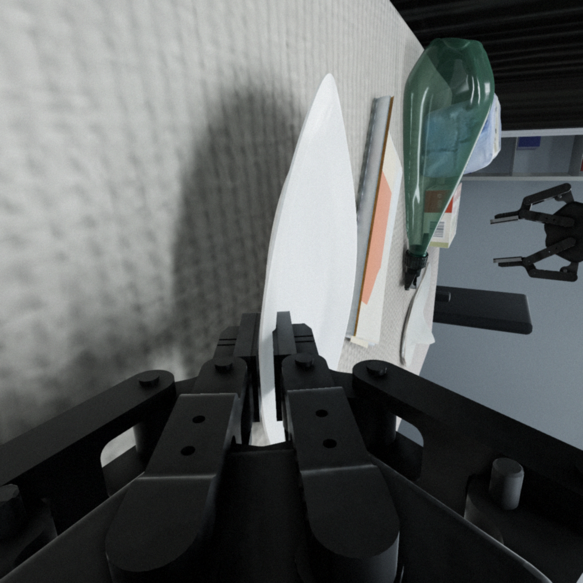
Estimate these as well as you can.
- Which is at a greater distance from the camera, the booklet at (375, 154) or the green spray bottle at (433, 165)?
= green spray bottle
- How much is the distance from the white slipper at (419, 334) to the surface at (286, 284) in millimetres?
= 587
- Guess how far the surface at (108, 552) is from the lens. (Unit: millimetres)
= 53
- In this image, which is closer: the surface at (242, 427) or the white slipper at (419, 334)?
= surface at (242, 427)
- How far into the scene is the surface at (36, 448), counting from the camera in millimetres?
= 83
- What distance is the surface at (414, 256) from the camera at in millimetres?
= 575
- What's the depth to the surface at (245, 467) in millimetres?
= 78
